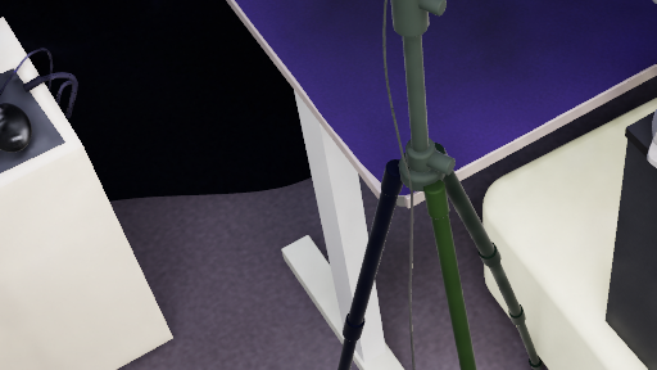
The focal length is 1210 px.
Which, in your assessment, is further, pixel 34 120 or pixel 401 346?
pixel 401 346

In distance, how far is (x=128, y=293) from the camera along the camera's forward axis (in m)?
2.327

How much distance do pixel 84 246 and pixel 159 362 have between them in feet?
1.338

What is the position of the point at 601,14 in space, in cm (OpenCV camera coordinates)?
(39.8, -24.8, 176.2)

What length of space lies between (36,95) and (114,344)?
58.3cm

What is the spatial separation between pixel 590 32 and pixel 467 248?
89.0 centimetres

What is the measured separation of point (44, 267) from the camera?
2152mm

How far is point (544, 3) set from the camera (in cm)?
179.0

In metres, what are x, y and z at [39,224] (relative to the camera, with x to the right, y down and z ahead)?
(-0.496, 0.067, 2.070)

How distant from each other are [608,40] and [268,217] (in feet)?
3.649

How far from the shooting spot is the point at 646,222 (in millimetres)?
1725

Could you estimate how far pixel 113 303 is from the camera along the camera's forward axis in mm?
2324

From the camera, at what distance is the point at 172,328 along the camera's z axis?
2520 mm

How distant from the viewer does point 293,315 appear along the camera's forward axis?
8.218ft

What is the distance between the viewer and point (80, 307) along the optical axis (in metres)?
2.279

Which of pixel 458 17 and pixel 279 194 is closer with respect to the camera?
pixel 458 17

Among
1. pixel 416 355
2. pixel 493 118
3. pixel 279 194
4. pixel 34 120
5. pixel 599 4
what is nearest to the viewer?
pixel 493 118
